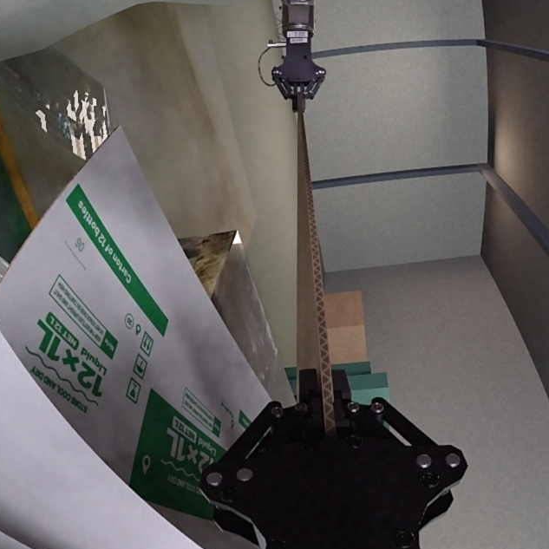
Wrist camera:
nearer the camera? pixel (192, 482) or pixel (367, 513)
pixel (367, 513)

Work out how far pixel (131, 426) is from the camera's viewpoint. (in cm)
47.0

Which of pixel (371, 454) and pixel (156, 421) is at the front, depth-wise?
pixel (371, 454)

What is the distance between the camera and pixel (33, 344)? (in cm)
32.8

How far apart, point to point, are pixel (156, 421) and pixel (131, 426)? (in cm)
6.8

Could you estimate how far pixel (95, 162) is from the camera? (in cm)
45.3

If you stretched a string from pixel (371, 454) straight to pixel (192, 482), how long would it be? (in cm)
60.8

